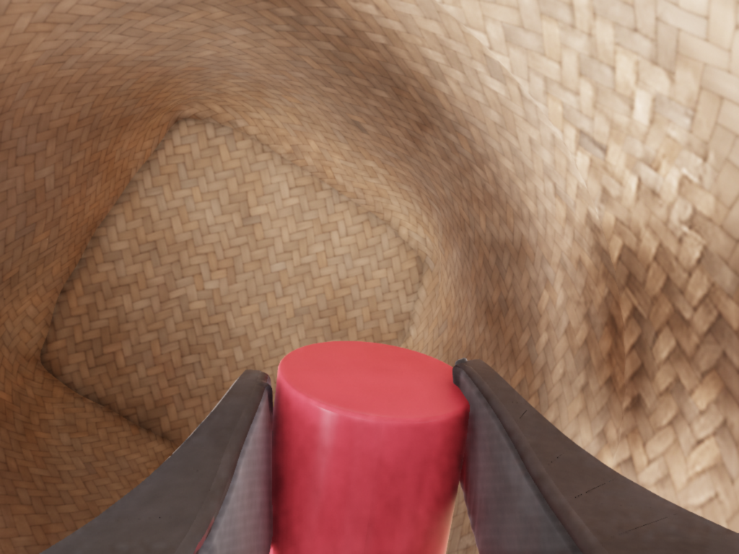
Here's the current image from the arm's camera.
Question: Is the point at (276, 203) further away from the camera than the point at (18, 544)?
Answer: yes

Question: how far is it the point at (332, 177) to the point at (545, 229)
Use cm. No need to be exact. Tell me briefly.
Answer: 15 cm or so.

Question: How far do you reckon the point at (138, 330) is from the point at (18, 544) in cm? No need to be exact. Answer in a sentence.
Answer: It comes to 11 cm.

